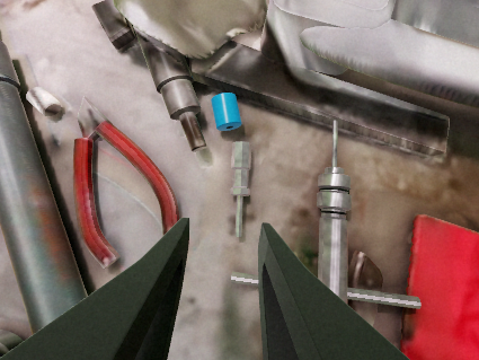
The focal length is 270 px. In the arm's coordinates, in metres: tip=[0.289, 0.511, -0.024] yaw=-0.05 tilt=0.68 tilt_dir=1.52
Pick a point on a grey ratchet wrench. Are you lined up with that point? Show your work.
Grey ratchet wrench: pixel (3, 113)
Going straight down, the gripper lands at: (224, 222)
Error right in the picture ≈ -0.126 m
Error up in the picture ≈ 0.053 m
Picture right, in the arm's axes = (cos(yaw), sin(yaw)) = (cos(-0.05), sin(-0.05)) = (0.999, -0.050)
Picture up, in the arm's axes = (-sin(yaw), cos(yaw)) = (0.050, 0.999)
Move = error right * picture right + error up * picture up = -0.126 * (0.999, -0.050) + 0.053 * (0.050, 0.999) = (-0.123, 0.059) m
Goal = tip + move = (0.289, 0.511) + (-0.123, 0.059) = (0.166, 0.570) m
Distance to move = sqrt((-0.123)^2 + 0.059^2) = 0.136 m
Lined up (within 0.02 m)? 0.136 >= 0.02, so no
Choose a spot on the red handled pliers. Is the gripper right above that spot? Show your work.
Red handled pliers: pixel (86, 212)
Going straight down, the gripper lands at: (224, 222)
Error right in the picture ≈ -0.079 m
Error up in the picture ≈ 0.002 m
Picture right, in the arm's axes = (cos(yaw), sin(yaw)) = (cos(-0.05), sin(-0.05)) = (0.999, -0.050)
Picture up, in the arm's axes = (-sin(yaw), cos(yaw)) = (0.050, 0.999)
Move = error right * picture right + error up * picture up = -0.079 * (0.999, -0.050) + 0.002 * (0.050, 0.999) = (-0.079, 0.006) m
Goal = tip + move = (0.289, 0.511) + (-0.079, 0.006) = (0.210, 0.517) m
Distance to move = sqrt((-0.079)^2 + 0.006^2) = 0.079 m
Lined up (within 0.02 m)? 0.079 >= 0.02, so no
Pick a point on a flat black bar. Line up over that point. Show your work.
Flat black bar: pixel (426, 124)
Going straight down, the gripper lands at: (224, 222)
Error right in the picture ≈ 0.132 m
Error up in the picture ≈ 0.072 m
Picture right, in the arm's axes = (cos(yaw), sin(yaw)) = (cos(-0.05), sin(-0.05)) = (0.999, -0.050)
Picture up, in the arm's axes = (-sin(yaw), cos(yaw)) = (0.050, 0.999)
Move = error right * picture right + error up * picture up = 0.132 * (0.999, -0.050) + 0.072 * (0.050, 0.999) = (0.135, 0.065) m
Goal = tip + move = (0.289, 0.511) + (0.135, 0.065) = (0.424, 0.576) m
Distance to move = sqrt(0.135^2 + 0.065^2) = 0.150 m
Lined up to begin with (within 0.02 m)? 0.150 >= 0.02, so no
